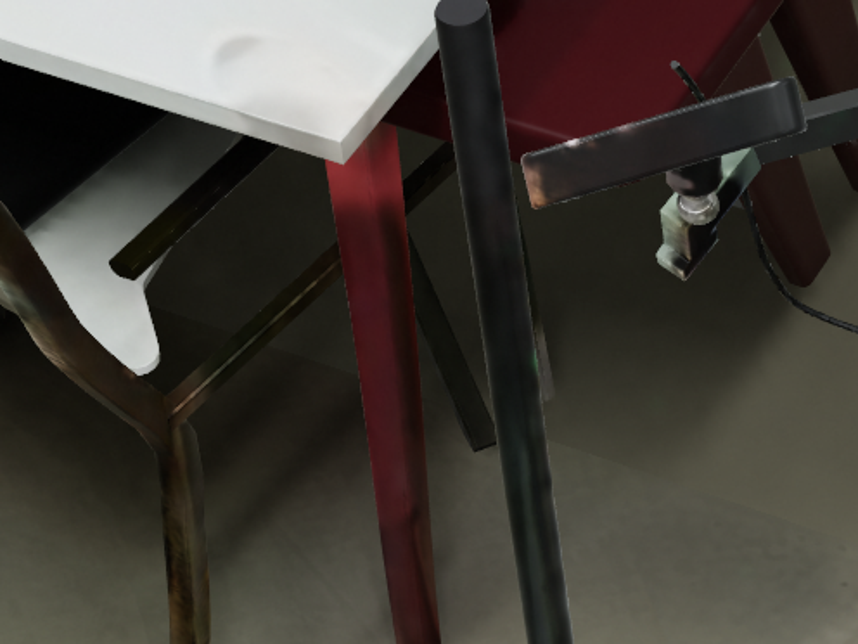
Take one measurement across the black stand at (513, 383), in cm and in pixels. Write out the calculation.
Actual size ≈ 2.7 cm
Endpoints: (489, 387), (539, 380)
Apparent size = √((539 - 489)² + (387 - 380)²) = 50 px
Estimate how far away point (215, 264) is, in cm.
380.7
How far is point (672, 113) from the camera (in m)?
2.19
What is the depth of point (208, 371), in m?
3.16
